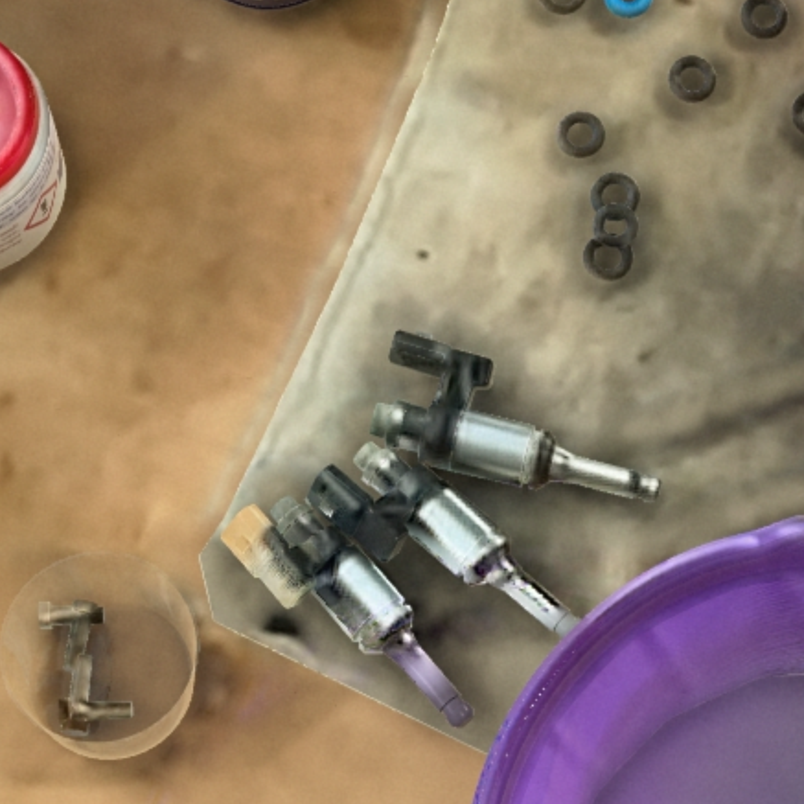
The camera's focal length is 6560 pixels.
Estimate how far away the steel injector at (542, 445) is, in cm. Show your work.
True span ≈ 6.8 cm
Endpoints: (432, 401), (660, 493)
Apparent span = √((660 - 432)² + (493 - 401)²) = 246 px
Depth = focal length × true span / apparent span = 6560 × 6.8 / 246 = 181.3 cm
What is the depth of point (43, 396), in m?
1.816
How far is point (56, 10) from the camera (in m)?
1.853
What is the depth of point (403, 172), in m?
1.835
